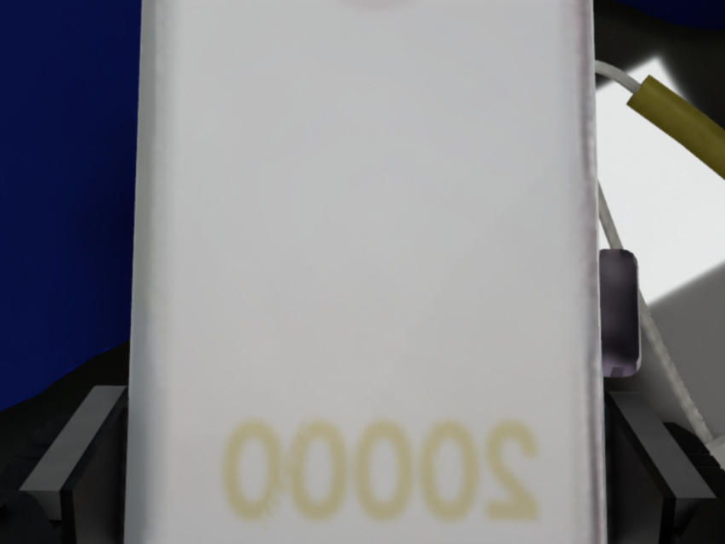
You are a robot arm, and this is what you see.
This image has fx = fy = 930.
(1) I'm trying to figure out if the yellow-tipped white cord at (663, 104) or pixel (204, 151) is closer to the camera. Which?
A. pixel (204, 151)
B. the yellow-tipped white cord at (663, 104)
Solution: A. pixel (204, 151)
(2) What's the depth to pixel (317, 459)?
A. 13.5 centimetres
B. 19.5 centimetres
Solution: A. 13.5 centimetres
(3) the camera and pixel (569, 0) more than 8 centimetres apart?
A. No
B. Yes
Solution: B. Yes
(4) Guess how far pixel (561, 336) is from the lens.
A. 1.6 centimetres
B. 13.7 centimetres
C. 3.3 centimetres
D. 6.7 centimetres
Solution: B. 13.7 centimetres
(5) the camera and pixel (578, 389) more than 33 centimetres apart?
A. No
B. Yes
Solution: A. No
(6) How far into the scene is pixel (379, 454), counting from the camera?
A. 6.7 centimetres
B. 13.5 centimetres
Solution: B. 13.5 centimetres
